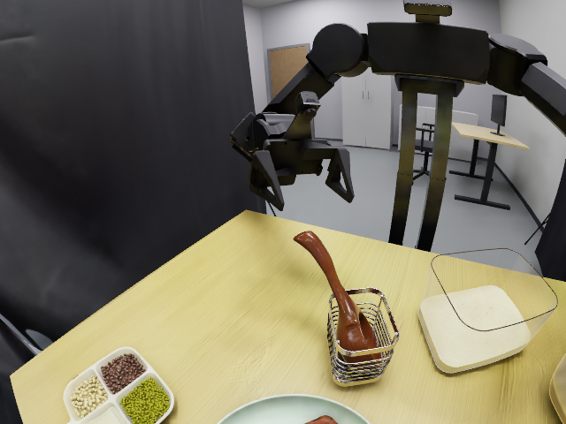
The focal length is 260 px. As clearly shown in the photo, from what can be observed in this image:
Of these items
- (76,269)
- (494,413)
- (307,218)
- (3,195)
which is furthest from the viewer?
(307,218)

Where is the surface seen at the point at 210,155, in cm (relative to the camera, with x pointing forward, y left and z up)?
(128.7, 37.6, 28.9)

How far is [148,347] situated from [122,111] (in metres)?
0.815

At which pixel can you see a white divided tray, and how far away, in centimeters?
(118,397), 25.0 centimeters

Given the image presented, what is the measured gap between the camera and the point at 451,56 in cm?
37.7

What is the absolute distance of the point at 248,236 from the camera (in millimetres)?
669

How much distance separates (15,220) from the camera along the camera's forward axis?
0.457m

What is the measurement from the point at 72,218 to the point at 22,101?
0.409 metres

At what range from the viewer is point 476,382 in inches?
9.62

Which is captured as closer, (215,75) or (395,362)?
(395,362)

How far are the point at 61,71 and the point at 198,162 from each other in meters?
0.770

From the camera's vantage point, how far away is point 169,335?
0.385m

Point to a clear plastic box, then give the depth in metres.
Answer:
(493, 269), 0.358 metres

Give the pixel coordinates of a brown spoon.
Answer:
(355,327)

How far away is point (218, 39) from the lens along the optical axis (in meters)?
1.185

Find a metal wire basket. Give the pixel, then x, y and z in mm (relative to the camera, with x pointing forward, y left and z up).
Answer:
(336,364), at (270, -64, -182)

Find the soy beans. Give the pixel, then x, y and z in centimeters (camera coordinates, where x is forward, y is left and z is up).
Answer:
(88,395), at (24.7, 29.5, -27.9)

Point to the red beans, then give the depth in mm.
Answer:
[127,373], 296 mm

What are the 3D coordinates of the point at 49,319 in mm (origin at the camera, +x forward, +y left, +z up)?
(552, 754, -348)

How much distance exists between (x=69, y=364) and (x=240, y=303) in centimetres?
35.6

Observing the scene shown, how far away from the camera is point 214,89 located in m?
1.224

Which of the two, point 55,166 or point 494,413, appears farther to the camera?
point 55,166

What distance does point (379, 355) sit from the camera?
0.997 feet
